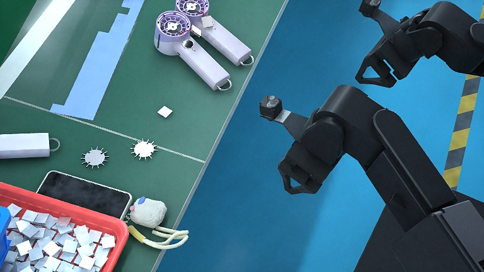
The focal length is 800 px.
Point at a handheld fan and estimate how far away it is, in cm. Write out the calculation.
Pixel: (8, 148)
Edge pixels: (29, 133), (30, 157)
Apparent size = sqrt((30 - 29)^2 + (157 - 133)^2) = 24 px
True size: about 4.2 cm
Depth = focal length * true size / apparent size = 800 * 4.2 / 24 = 140.0 cm
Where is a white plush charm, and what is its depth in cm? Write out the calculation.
Pixel: (150, 214)
Edge pixels: (133, 204), (176, 247)
Apparent size = sqrt((176 - 133)^2 + (247 - 204)^2) = 61 px
True size: about 9.8 cm
Depth = focal length * true size / apparent size = 800 * 9.8 / 61 = 128.5 cm
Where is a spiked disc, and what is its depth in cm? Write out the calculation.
Pixel: (93, 155)
Edge pixels: (80, 159), (108, 156)
Apparent size = sqrt((108 - 80)^2 + (159 - 156)^2) = 28 px
True size: about 4.8 cm
Depth = focal length * true size / apparent size = 800 * 4.8 / 28 = 137.1 cm
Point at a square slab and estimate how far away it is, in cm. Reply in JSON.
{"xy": [31, 233], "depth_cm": 123.9}
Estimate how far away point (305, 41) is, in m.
2.56
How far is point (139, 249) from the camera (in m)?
1.25
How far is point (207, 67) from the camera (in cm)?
147.0
